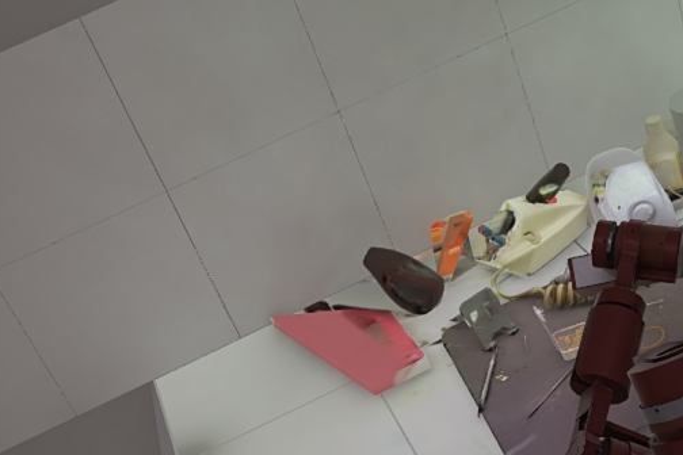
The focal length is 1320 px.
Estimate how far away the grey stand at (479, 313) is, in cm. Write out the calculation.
Physical size ≈ 6.5 cm
Opposite edges: (465, 300), (497, 330)
Size in pixels = √((497 - 465)² + (330 - 300)²) = 44 px
Depth = focal length · physical size / size in pixels = 1320 · 6.5 / 44 = 195.0 cm
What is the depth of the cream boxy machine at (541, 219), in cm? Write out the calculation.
Physical size ≈ 18.8 cm
Opposite edges: (487, 263), (575, 192)
Size in pixels = √((575 - 487)² + (263 - 192)²) = 113 px
Depth = focal length · physical size / size in pixels = 1320 · 18.8 / 113 = 219.6 cm
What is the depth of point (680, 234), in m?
1.506
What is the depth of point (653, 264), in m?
1.512
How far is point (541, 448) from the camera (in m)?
1.757
